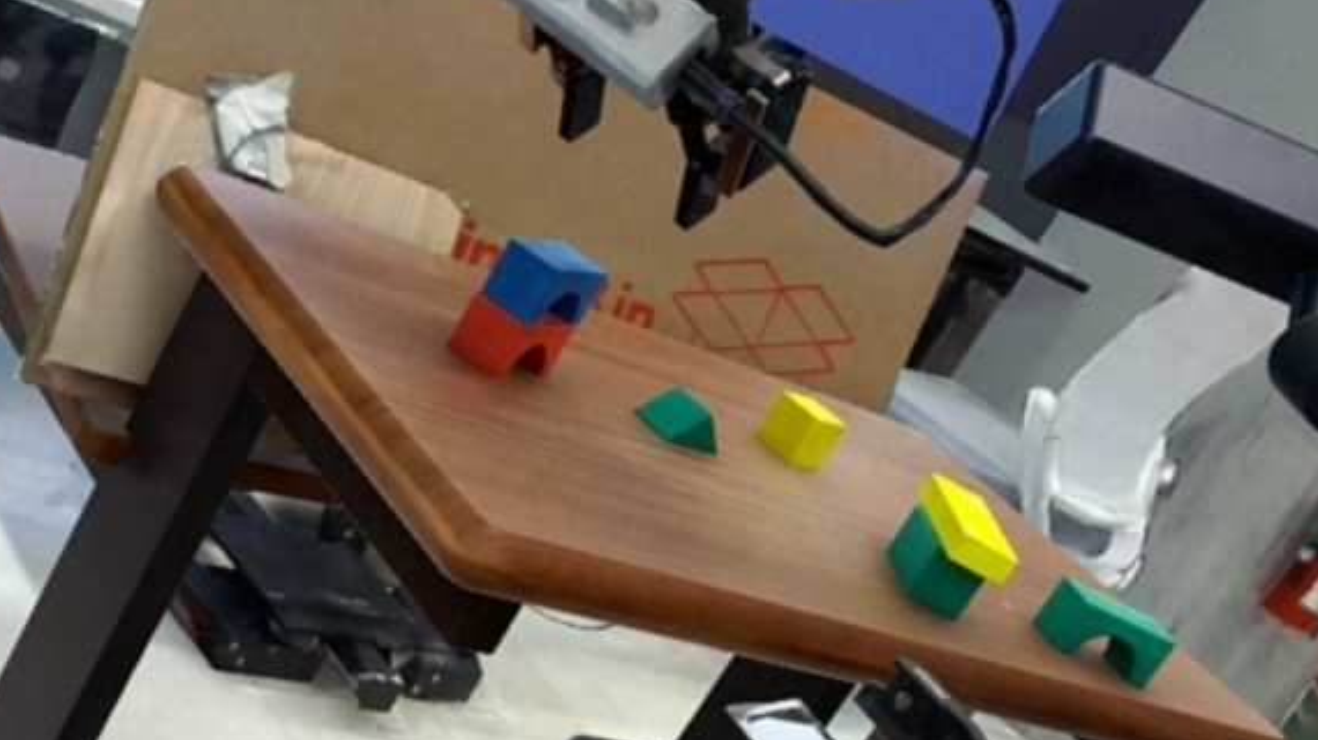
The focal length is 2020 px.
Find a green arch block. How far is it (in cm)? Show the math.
Location: (1143, 655)
Endpoints: (1043, 604), (1162, 661)
Apparent size = sqrt((1162 - 1043)**2 + (661 - 604)**2) = 132 px
True size ~ 6.6 cm
Distance = focal length * true size / apparent size = 2020 * 6.6 / 132 = 101.0 cm
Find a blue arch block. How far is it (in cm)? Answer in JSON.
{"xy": [535, 287], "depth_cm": 91.5}
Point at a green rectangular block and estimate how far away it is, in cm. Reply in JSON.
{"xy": [919, 583], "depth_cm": 96.5}
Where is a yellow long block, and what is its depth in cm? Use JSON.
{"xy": [979, 537], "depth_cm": 94.2}
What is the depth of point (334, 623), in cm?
231.1
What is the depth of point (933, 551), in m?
0.96
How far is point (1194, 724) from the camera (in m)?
1.05
